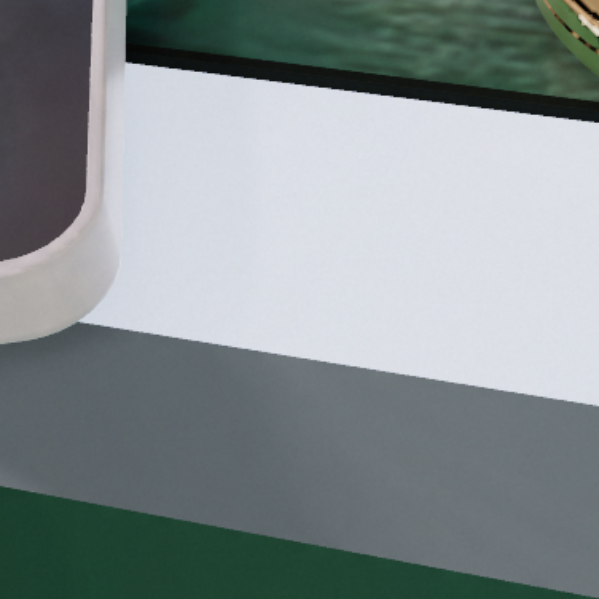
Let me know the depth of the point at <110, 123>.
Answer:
roughly 264 millimetres
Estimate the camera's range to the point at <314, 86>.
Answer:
roughly 285 millimetres
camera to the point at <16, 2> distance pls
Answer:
roughly 279 millimetres
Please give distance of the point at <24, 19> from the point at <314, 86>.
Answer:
roughly 38 millimetres
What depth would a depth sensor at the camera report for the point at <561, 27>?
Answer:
roughly 273 millimetres
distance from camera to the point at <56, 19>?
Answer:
roughly 276 millimetres
